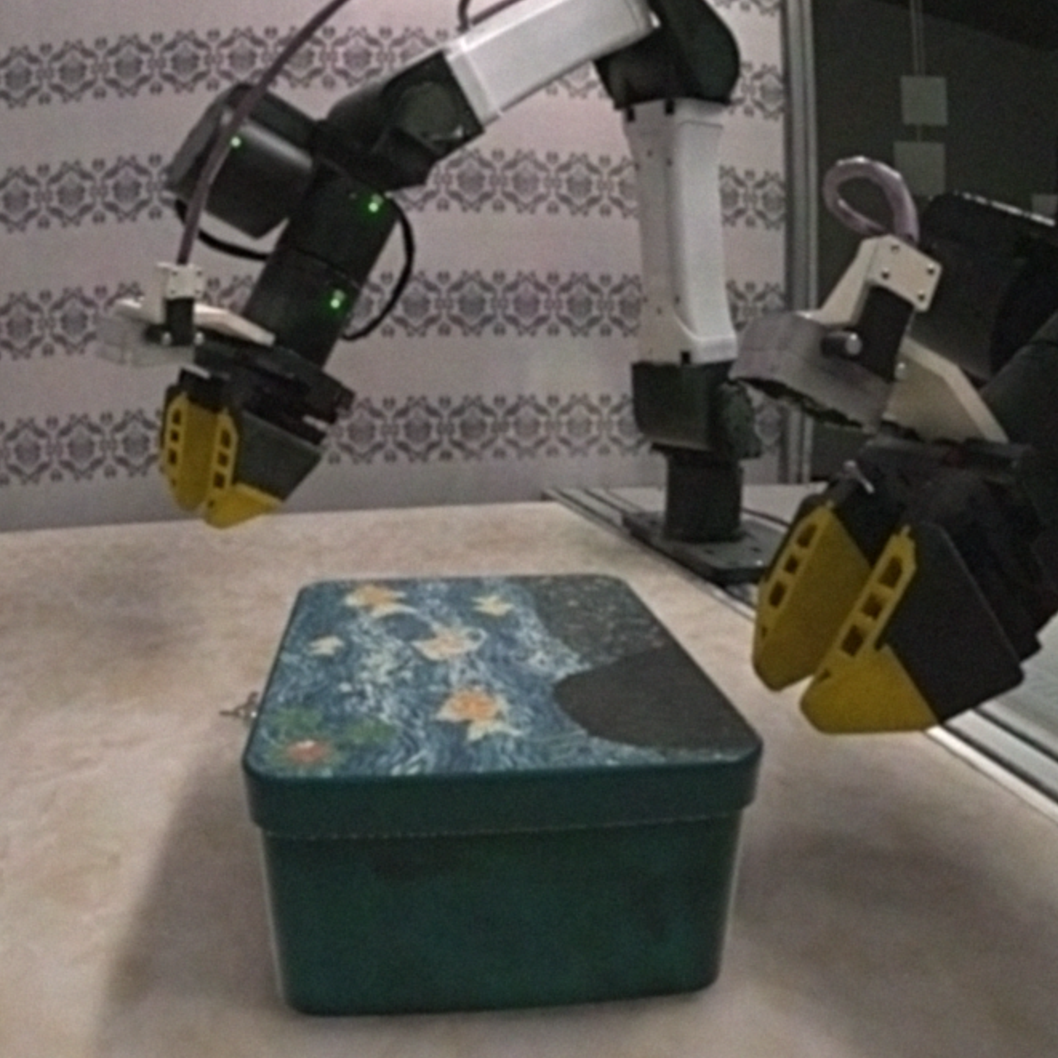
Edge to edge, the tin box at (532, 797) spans 0.122 m.
